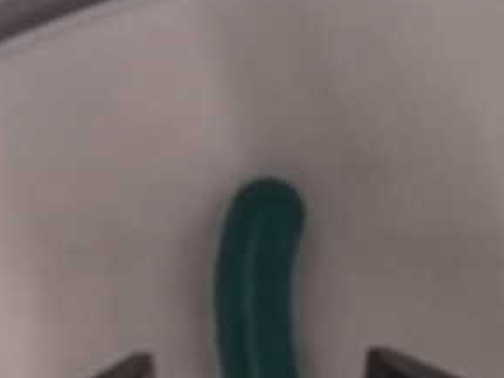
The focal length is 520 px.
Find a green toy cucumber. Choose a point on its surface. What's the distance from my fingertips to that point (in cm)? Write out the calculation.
Where the fingertips would meet: pixel (261, 374), depth ≈ 10.9 cm
Green toy cucumber: pixel (246, 314), depth ≈ 13.2 cm
Forward = object depth − fingertip depth = 13.2 − 10.9 = 2.3 cm
Right of the fingertips ≈ -0.1 cm
Down from the fingertips ≈ -1.1 cm
Straight-line distance = √(forward² + right² + down²) = √(2.3² + (-0.1)² + (-1.1)²) = 2.6 cm
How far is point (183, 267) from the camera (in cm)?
15.7
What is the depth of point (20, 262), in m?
0.159
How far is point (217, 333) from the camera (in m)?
0.138
